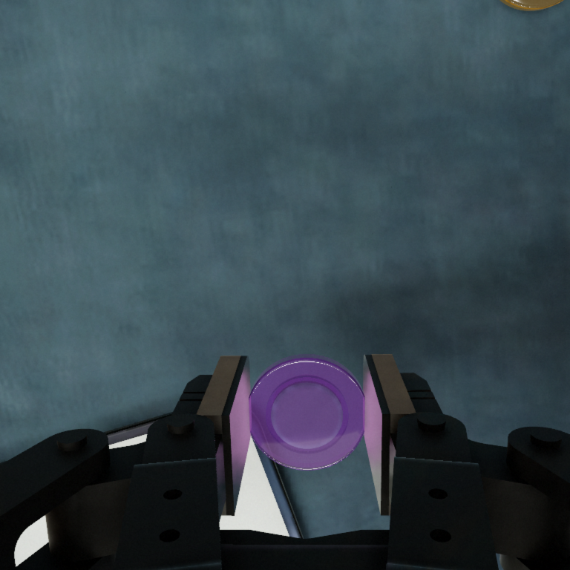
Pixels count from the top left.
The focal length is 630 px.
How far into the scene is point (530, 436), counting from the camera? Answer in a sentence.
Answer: It's roughly 106 millimetres from the lens.
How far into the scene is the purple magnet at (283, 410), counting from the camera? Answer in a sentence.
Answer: The purple magnet at (283, 410) sits about 155 millimetres away.
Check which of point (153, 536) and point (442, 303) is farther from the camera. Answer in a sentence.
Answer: The more distant is point (442, 303).
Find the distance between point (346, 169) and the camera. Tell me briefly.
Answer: 199 millimetres from the camera.
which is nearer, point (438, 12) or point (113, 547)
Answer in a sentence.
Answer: Point (113, 547) is closer to the camera.
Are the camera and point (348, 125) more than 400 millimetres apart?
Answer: no
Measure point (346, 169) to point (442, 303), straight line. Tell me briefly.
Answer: Somewhere around 54 millimetres.
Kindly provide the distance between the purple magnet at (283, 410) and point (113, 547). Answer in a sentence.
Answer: It's about 56 millimetres.
